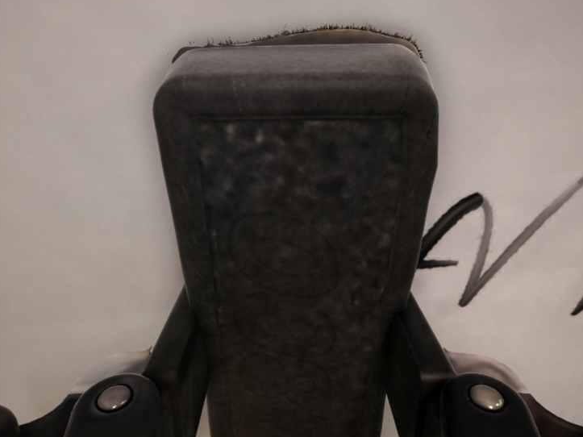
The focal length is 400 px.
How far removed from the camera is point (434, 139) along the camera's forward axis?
6.6 cm

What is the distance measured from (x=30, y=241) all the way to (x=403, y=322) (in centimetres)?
9.5

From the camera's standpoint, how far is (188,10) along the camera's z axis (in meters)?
0.079

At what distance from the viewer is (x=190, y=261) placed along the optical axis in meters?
0.076

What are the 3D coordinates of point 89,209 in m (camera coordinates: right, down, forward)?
(-0.051, -0.002, 0.101)

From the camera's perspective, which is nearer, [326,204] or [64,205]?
[326,204]

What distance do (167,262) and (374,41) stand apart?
7.6 cm

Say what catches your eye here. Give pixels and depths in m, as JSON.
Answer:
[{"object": "black eraser", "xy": [319, 181], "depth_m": 0.069}]

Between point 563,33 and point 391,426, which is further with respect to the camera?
point 391,426

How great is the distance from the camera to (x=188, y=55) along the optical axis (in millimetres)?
75

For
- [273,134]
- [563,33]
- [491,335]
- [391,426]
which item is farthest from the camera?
[391,426]

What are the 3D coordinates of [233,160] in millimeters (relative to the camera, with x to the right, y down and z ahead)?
(-10, -10, 67)

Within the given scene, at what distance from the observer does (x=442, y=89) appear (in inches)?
3.56

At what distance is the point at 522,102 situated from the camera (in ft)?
0.306

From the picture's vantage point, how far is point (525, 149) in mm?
100

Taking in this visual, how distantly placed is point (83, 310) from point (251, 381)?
0.058 m

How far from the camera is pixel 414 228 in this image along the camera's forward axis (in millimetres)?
74

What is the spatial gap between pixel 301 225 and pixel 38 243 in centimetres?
7.6
